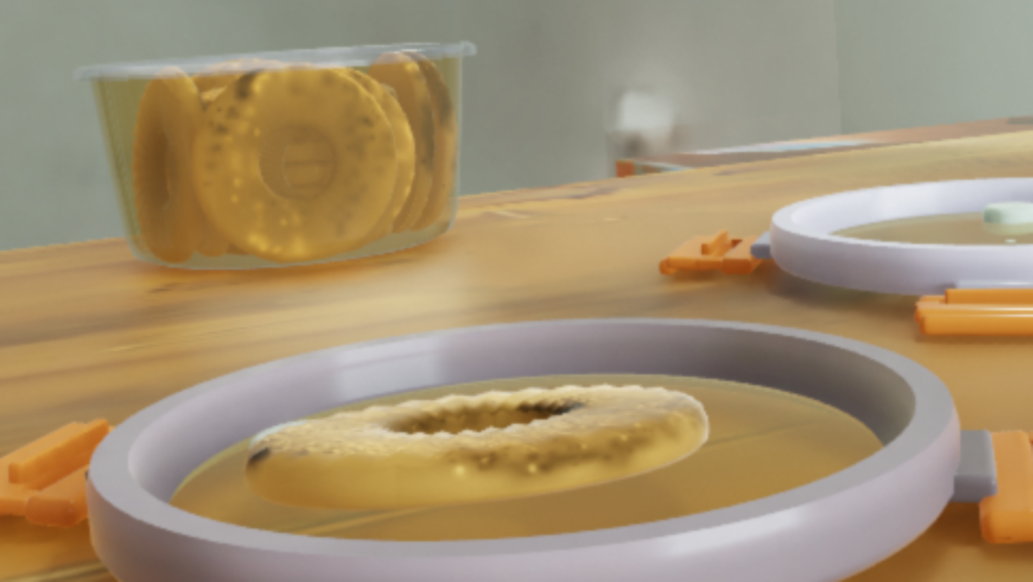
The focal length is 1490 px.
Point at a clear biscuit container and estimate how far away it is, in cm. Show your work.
Position in the image: (238, 155)
Endpoints: (109, 170), (459, 146)
Apparent size = √((459 − 109)² + (170 − 146)²) = 351 px
Actual size ≈ 9.9 cm
Distance = focal length × actual size ÷ apparent size = 1490 × 9.9 ÷ 351 = 42.0 cm
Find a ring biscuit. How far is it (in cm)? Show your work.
Position in the image: (518, 461)
Endpoints: (244, 472), (707, 423)
Apparent size = √((707 − 244)² + (472 − 423)²) = 466 px
Actual size ≈ 5.9 cm
Distance = focal length × actual size ÷ apparent size = 1490 × 5.9 ÷ 466 = 18.9 cm
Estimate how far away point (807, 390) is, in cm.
24.1
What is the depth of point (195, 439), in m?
0.226
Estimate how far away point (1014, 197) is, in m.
0.418
